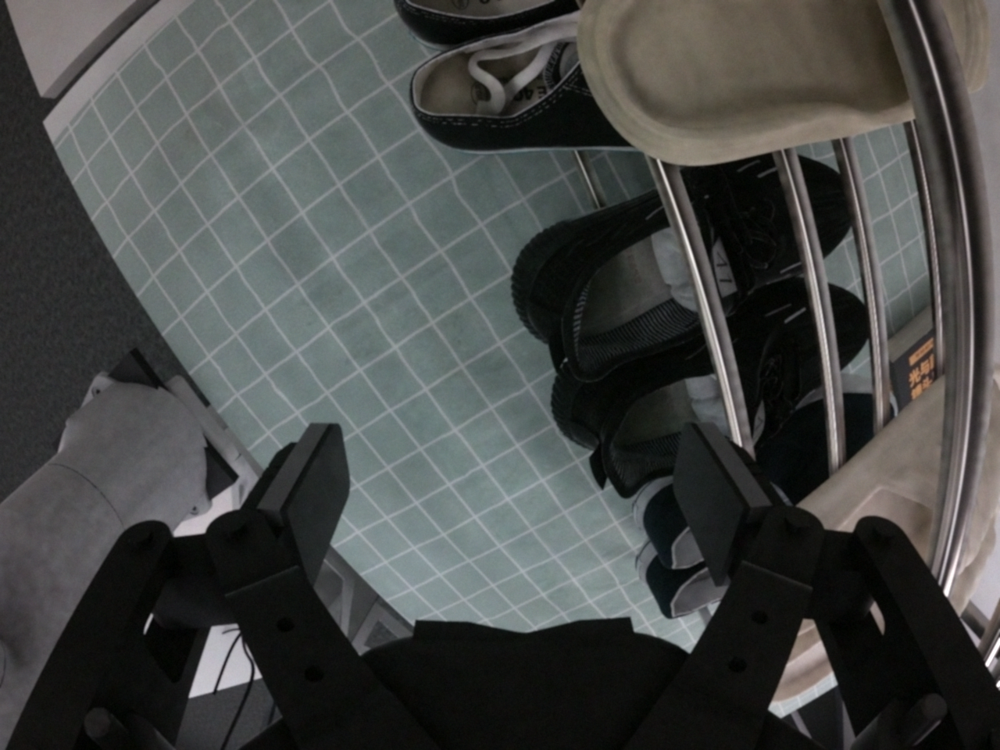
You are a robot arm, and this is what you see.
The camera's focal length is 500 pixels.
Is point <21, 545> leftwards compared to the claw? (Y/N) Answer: Y.
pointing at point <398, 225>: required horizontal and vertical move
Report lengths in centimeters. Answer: 8.6 to the left, 2.1 up
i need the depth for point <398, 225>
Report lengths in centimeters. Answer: 39.2
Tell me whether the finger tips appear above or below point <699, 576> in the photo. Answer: Above.
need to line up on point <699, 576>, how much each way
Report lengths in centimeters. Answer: 18.7 to the right, 28.1 down
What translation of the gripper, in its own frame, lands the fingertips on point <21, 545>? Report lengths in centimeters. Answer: 32.7 to the left, 12.5 down, 4.1 forward
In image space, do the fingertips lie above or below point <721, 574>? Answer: Above.
